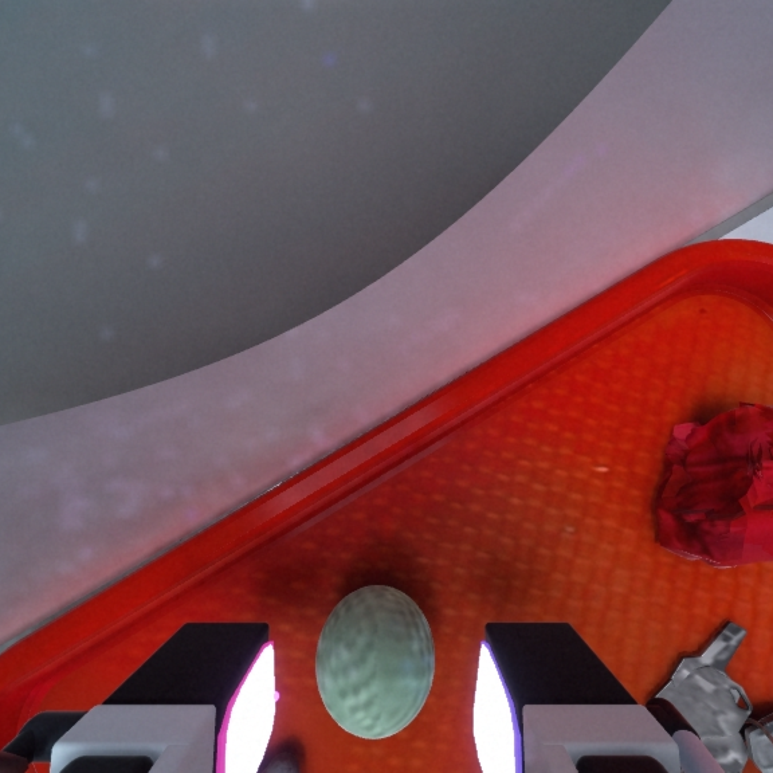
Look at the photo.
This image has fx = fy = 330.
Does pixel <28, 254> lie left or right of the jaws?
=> Left
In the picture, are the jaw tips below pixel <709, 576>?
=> Yes
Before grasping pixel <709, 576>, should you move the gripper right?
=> Yes
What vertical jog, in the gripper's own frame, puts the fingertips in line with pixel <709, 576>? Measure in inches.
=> Up: 0.4 inches
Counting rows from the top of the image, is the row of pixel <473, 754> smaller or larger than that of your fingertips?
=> Larger
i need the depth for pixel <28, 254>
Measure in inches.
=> Roughly 5.6 inches
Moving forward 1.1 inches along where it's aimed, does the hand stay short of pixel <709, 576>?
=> Yes
